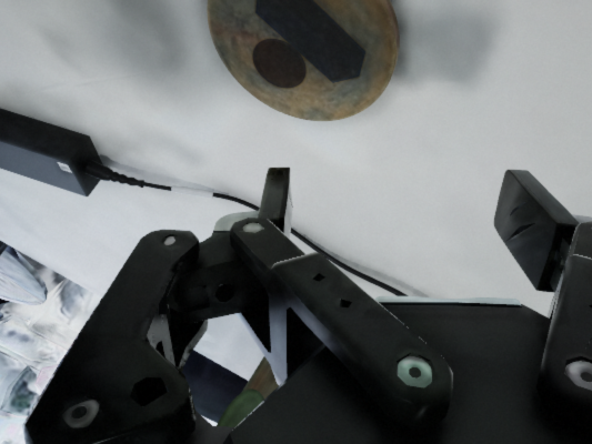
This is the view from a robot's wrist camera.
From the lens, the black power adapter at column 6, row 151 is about 39.9 centimetres away.
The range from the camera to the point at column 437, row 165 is 28.6 centimetres.
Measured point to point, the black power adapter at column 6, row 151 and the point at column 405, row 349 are 42.2 centimetres apart.
